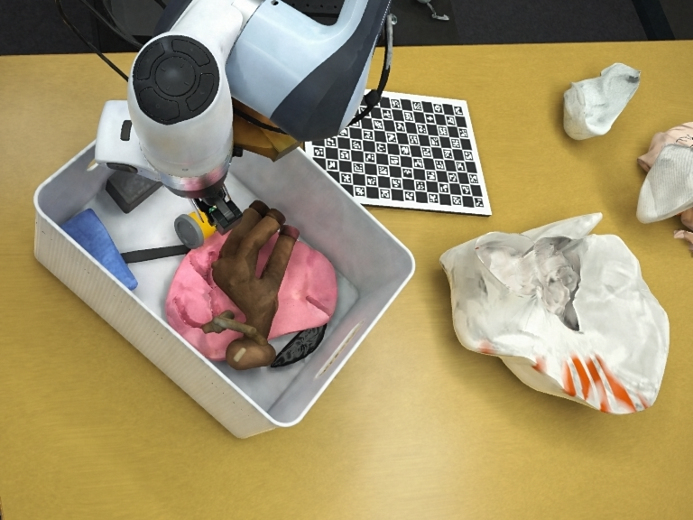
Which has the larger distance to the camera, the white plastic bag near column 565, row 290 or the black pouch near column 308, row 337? the white plastic bag
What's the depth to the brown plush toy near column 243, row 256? 40.2 inches
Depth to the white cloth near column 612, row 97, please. 55.9 inches
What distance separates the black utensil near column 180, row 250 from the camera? 41.7 inches
